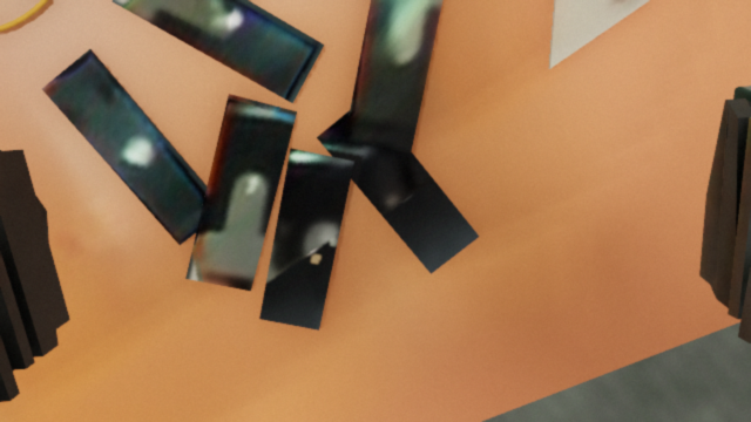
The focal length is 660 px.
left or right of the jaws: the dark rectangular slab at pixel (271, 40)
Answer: left
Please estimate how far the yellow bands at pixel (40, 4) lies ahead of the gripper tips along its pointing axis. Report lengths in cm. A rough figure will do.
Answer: around 14 centimetres
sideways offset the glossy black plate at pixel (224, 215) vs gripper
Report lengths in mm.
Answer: 45 millimetres left
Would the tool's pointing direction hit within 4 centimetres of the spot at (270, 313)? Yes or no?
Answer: no
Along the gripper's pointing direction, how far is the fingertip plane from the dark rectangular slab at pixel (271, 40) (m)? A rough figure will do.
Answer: around 0.14 metres
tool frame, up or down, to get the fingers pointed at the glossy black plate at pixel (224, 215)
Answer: down
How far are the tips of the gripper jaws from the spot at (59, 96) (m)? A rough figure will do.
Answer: around 0.17 metres
